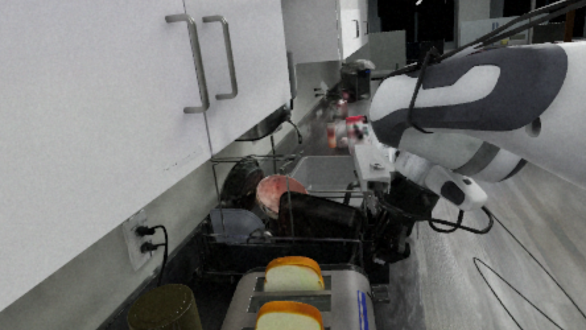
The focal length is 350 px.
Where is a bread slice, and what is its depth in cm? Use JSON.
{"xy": [287, 324], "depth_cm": 48.3}
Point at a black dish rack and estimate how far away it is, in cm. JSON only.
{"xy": [238, 260], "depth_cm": 83.8}
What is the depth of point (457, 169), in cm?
39.9
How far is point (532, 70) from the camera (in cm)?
21.0
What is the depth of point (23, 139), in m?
0.233
